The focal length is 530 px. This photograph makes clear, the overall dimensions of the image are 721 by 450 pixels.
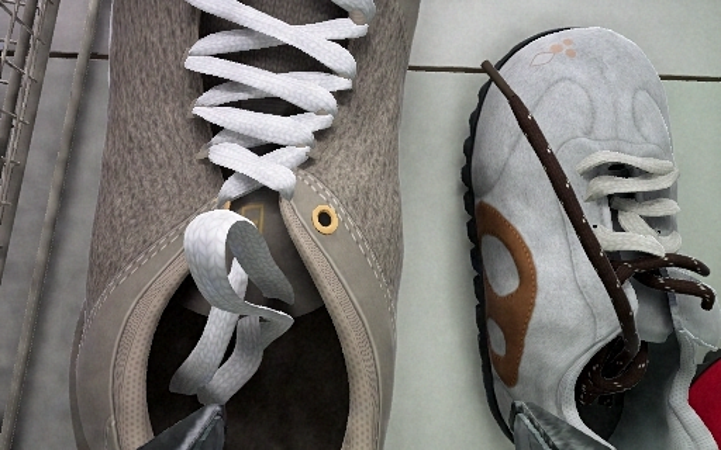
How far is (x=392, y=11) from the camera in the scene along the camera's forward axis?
0.524 ft

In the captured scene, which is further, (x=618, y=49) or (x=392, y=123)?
(x=618, y=49)

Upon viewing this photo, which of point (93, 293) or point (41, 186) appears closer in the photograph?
point (93, 293)

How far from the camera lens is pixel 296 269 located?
0.419ft

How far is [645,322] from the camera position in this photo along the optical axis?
0.17 m

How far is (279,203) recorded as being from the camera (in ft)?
0.41

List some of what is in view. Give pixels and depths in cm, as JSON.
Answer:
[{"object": "small grey shoe", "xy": [603, 235], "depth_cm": 17.3}]

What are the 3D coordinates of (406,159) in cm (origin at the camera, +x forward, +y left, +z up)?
(21.9, -1.9, 2.7)

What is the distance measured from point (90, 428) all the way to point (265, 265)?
62 mm

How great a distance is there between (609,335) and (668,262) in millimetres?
29

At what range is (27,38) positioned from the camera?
163mm

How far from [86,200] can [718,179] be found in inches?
10.48

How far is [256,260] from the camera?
111 millimetres

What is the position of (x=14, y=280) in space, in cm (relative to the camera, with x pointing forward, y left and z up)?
(19.5, 12.6, -2.0)

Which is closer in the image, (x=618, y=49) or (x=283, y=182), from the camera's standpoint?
(x=283, y=182)

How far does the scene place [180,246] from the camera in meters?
0.13

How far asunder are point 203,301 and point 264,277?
0.080 ft

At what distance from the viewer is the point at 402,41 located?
0.543ft
